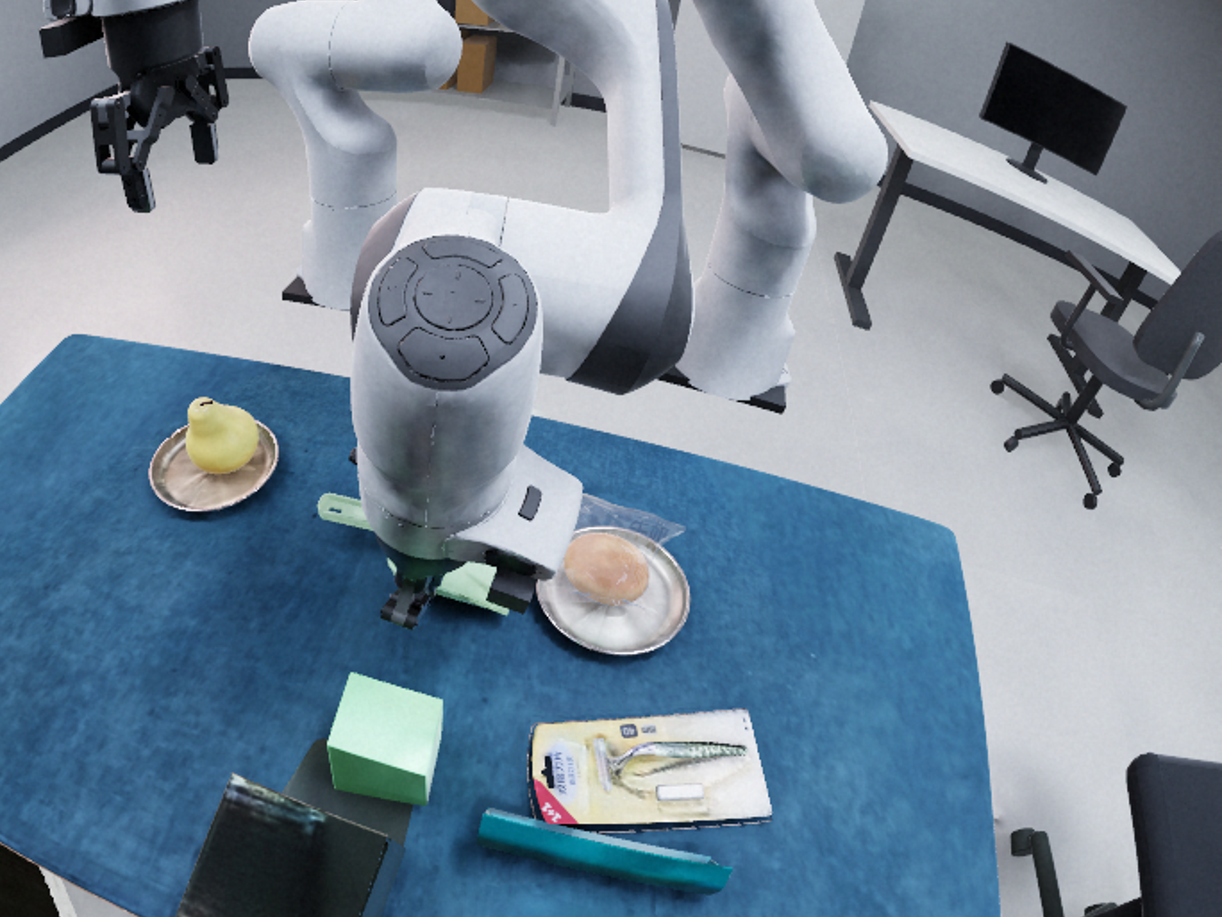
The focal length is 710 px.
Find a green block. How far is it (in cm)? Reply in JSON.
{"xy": [406, 737], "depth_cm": 44.9}
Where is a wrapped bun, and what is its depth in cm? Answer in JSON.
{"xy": [610, 542], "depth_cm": 60.8}
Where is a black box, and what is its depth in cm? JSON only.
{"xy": [301, 889], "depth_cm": 36.1}
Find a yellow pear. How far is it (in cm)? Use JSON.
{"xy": [227, 438], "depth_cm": 63.1}
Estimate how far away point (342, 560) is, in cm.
62.1
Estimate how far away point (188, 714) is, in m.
0.51
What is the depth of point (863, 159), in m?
0.53
